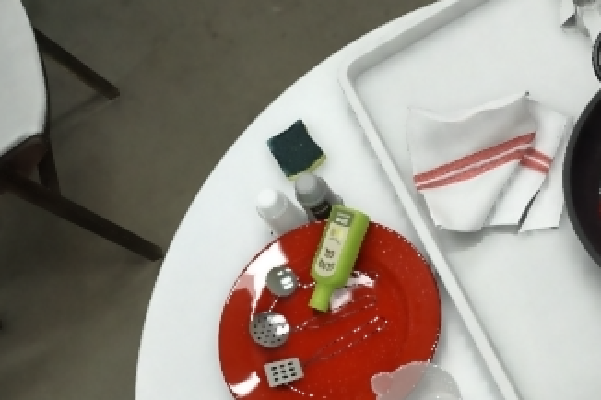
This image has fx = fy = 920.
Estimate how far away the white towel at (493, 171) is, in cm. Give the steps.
Actual span: about 13.0 cm
Edge pixels: (486, 103), (500, 224)
Apparent span = sqrt((500 - 486)^2 + (224 - 103)^2) = 122 px
Depth = focal length * actual span / apparent span = 920 * 13.0 / 122 = 98.0 cm
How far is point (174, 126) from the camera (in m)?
2.21
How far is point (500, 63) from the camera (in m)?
1.07
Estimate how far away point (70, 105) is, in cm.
236.7
